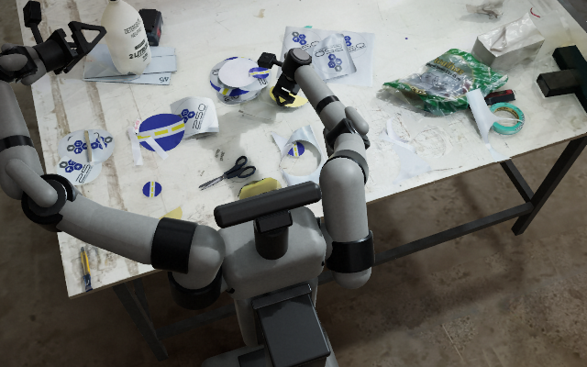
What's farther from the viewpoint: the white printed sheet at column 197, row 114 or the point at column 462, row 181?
the point at column 462, row 181
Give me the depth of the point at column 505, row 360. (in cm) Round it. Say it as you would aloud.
two hundred thirty-one centimetres
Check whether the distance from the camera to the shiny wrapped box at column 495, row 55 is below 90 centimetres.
no
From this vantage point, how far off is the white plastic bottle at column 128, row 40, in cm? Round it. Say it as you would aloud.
one hundred sixty-seven centimetres
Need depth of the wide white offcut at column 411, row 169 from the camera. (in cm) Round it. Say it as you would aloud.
one hundred sixty-four centimetres
